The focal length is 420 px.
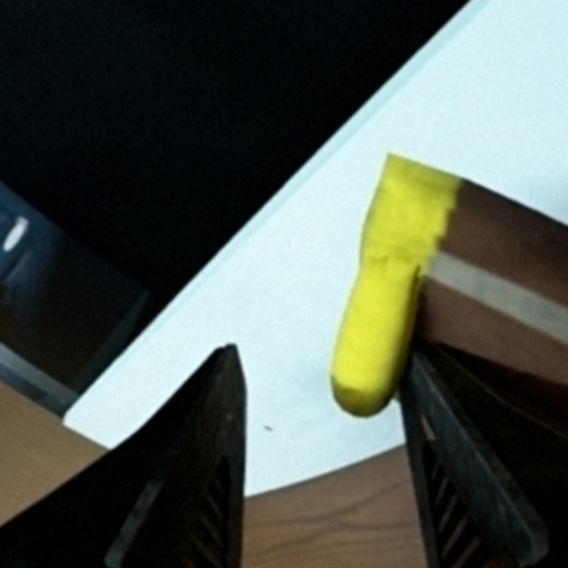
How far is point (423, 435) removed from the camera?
0.07m

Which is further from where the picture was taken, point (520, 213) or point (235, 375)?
point (235, 375)

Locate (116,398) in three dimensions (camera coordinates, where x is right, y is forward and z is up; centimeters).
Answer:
(-24.4, 58.3, -17.6)

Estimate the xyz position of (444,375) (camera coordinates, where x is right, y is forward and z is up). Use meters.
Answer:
(0.026, 0.066, -0.016)

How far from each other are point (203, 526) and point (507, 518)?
0.148ft

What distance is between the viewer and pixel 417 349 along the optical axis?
7.5 centimetres

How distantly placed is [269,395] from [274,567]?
37.4 cm

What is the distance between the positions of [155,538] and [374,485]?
0.62 m

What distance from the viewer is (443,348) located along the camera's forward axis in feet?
0.26

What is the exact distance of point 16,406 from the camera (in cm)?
66.6

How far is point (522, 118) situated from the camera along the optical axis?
0.814 feet

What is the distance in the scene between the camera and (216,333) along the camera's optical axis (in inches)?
17.32

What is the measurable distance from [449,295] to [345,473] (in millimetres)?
651

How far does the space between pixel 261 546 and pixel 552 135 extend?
2.520ft

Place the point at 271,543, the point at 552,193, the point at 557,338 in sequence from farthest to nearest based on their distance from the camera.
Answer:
the point at 271,543
the point at 552,193
the point at 557,338

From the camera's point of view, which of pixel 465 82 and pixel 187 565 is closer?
pixel 187 565

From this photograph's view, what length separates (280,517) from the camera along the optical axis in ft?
2.28

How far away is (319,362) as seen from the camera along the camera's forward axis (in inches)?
17.90

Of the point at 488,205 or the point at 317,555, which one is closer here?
the point at 488,205

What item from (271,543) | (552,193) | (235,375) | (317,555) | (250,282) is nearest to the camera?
(235,375)

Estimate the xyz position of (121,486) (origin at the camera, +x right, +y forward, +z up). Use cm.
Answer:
(-1.9, 4.6, -2.5)

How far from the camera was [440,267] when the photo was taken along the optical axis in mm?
67
